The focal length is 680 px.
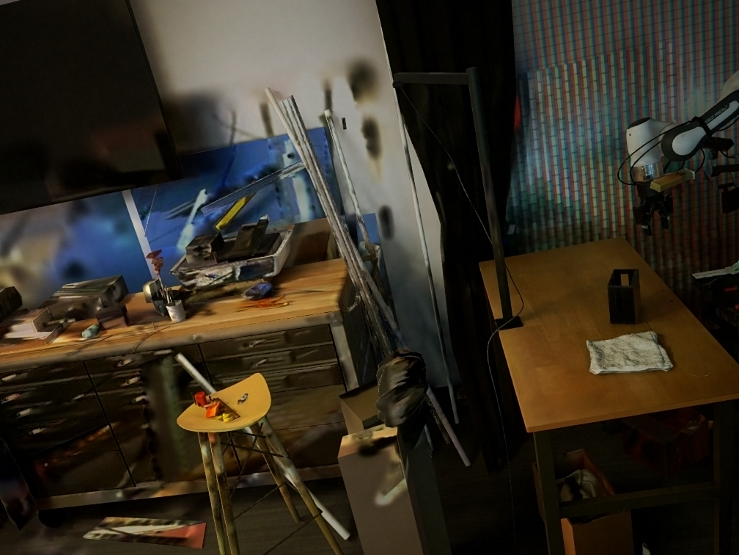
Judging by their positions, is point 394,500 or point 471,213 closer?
point 394,500

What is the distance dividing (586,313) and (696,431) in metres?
0.795

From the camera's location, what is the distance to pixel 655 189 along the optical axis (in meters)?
2.022

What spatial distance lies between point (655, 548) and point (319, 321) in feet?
4.797

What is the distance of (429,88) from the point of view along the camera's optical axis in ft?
9.308

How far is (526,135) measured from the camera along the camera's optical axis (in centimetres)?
293.0

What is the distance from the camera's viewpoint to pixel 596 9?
2726mm

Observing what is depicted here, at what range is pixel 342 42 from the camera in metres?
3.046

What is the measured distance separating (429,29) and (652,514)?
2071 mm

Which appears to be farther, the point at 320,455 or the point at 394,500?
the point at 320,455

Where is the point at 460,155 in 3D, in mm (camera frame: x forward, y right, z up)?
(2918, 389, 521)

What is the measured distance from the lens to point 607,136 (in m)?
2.916

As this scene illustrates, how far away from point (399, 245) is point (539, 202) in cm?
72.7

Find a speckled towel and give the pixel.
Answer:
[638, 358]

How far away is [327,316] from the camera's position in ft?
8.680

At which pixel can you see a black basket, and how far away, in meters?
[630,306], 2.150 meters

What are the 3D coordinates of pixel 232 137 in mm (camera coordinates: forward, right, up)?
(3247, -653, 663)

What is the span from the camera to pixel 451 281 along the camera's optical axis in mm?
3045

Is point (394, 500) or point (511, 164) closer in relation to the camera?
point (394, 500)
